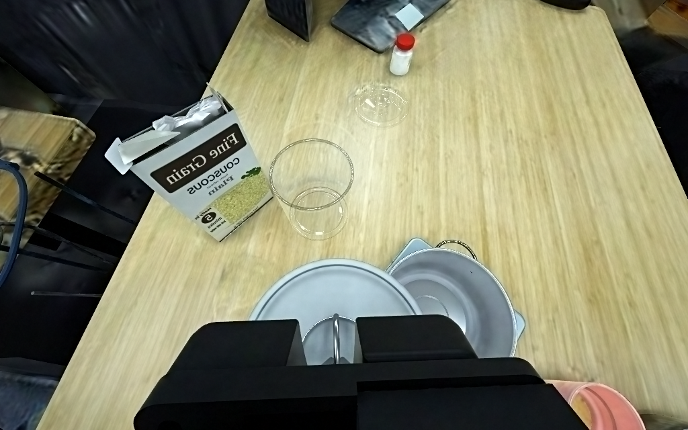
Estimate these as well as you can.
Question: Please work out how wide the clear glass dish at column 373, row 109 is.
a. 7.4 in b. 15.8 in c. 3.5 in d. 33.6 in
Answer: c.

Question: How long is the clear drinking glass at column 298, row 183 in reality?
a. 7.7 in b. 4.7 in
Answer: b.

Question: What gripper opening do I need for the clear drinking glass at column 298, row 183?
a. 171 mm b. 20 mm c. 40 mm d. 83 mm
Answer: d.

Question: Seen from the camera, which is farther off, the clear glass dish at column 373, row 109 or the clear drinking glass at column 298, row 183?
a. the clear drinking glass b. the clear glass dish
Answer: b.

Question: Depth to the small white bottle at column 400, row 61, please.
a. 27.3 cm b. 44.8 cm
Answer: b.

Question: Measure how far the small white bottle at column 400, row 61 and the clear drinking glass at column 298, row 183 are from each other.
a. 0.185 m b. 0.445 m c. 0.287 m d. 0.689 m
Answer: c.

